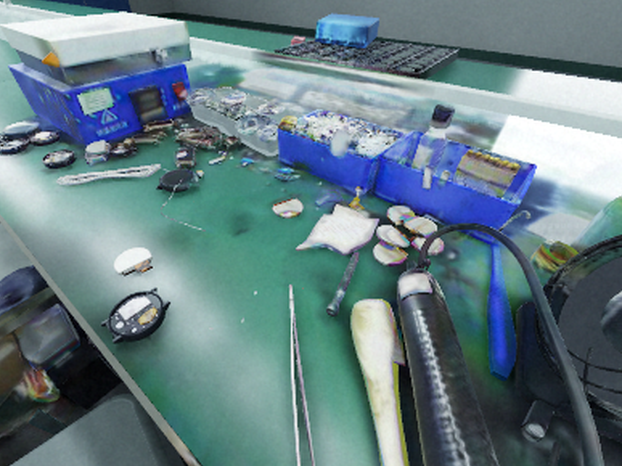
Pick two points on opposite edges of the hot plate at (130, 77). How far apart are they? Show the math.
Actual size ≈ 29.1 cm
Opposite edges: (19, 87), (186, 70)
Size in pixels = √((186 - 19)² + (87 - 70)²) = 168 px
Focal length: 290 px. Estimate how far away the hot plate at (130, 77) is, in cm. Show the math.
Depth = focal length × actual size / size in pixels = 290 × 29.1 / 168 = 50.2 cm
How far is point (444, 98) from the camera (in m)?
0.628
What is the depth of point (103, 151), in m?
0.433
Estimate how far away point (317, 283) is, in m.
0.269
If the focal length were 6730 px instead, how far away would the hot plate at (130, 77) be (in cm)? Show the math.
Depth = focal length × actual size / size in pixels = 6730 × 29.1 / 168 = 1165.7 cm
